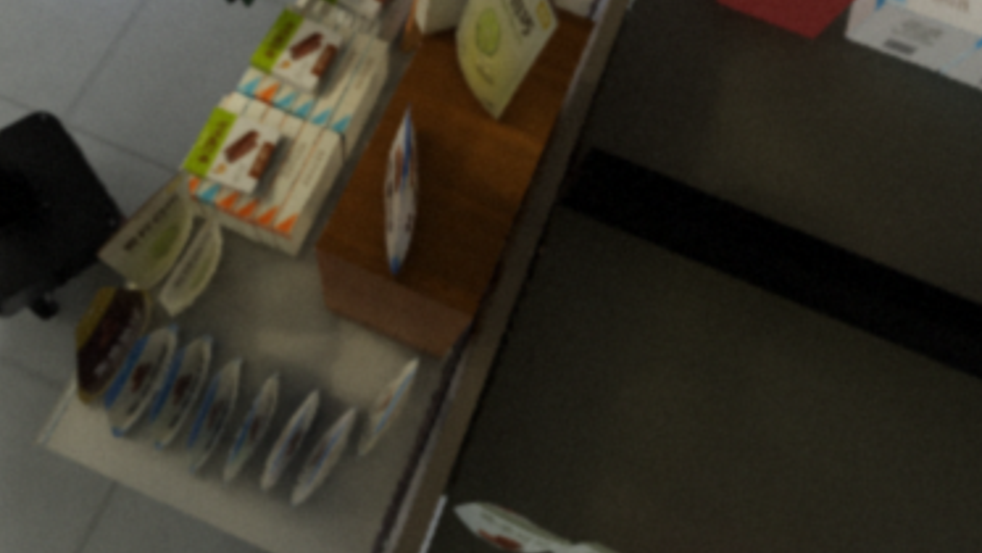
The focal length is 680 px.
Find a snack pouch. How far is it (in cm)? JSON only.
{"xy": [177, 375], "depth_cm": 82.1}
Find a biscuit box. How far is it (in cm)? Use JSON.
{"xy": [330, 156], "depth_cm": 95.6}
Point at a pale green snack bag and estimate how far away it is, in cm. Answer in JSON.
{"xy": [525, 22], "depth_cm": 62.9}
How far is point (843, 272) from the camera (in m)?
0.939
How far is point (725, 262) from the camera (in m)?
1.011
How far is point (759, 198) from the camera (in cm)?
108.6
